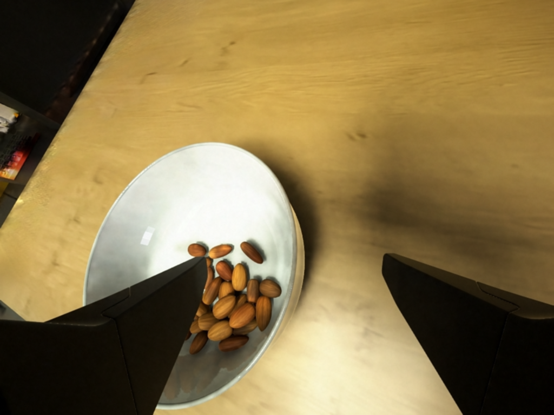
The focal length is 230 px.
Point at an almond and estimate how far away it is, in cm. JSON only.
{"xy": [240, 285], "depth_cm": 19.6}
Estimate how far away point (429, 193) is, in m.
0.18
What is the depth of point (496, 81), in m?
0.19
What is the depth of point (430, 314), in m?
0.07
